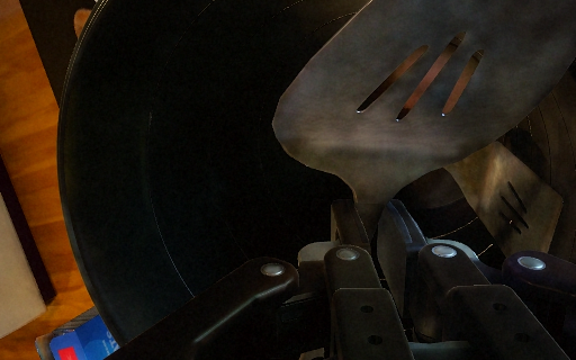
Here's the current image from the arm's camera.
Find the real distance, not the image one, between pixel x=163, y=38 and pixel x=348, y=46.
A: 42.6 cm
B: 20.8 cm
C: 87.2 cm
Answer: B
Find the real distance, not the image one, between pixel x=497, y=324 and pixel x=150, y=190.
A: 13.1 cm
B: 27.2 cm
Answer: B
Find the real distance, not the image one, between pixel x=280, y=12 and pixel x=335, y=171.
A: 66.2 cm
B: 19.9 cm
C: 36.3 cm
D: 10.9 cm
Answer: B
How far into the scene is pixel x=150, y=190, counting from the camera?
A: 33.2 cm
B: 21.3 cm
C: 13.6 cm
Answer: A
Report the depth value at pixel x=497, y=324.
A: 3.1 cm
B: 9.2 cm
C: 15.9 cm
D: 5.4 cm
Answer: B
